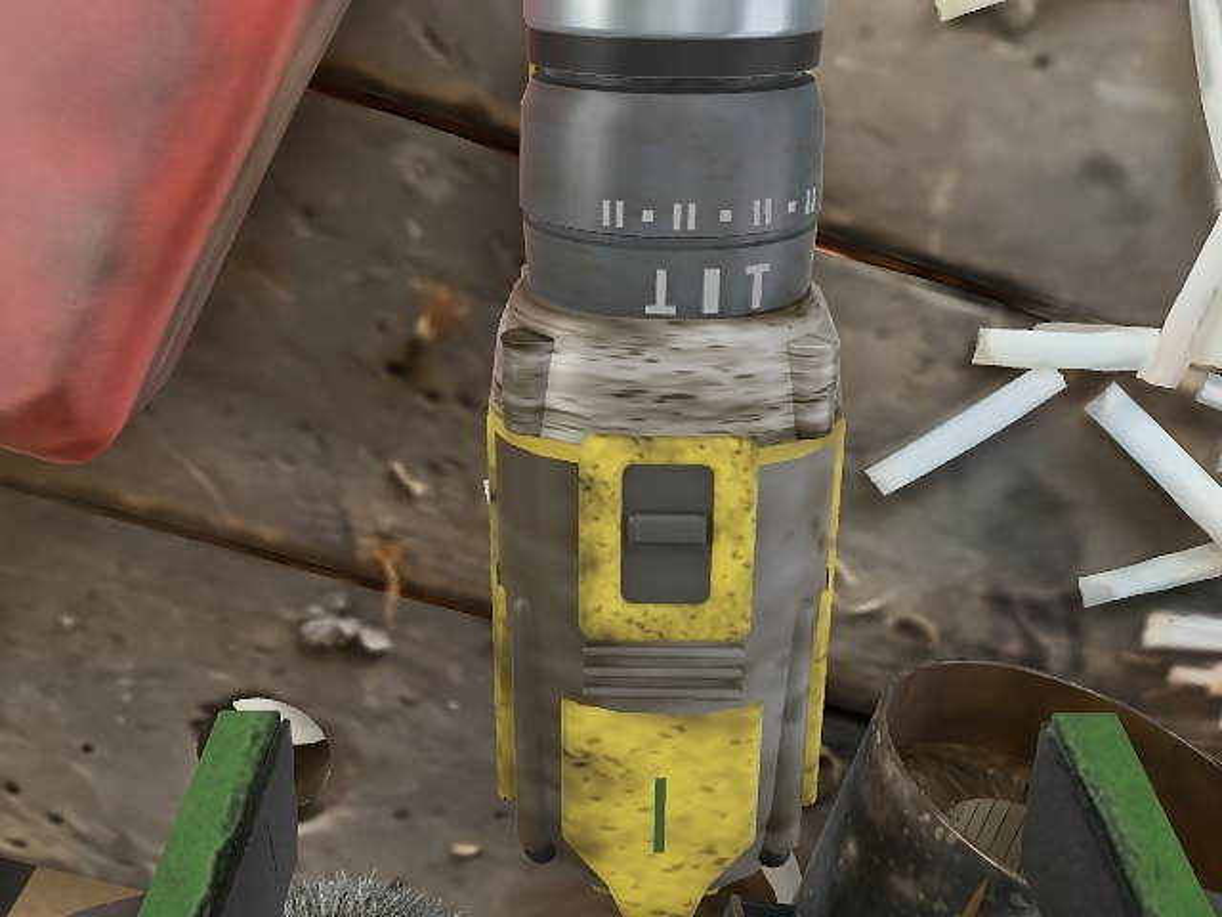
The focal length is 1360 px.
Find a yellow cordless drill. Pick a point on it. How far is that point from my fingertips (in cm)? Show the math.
Where the fingertips would meet: pixel (659, 715), depth ≈ 17.3 cm
Yellow cordless drill: pixel (703, 310), depth ≈ 18.3 cm
Forward = object depth - fingertip depth = 18.3 - 17.3 = 1.0 cm
Right of the fingertips ≈ 0.6 cm
Down from the fingertips ≈ -5.3 cm
Distance = √(forward² + right² + down²) = √(1.0² + 0.6² + (-5.3)²) = 5.4 cm
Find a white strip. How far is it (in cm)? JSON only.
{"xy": [1158, 442], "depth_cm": 42.6}
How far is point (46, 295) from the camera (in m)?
0.32
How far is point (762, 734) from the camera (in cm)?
20.8
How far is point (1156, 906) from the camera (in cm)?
12.8
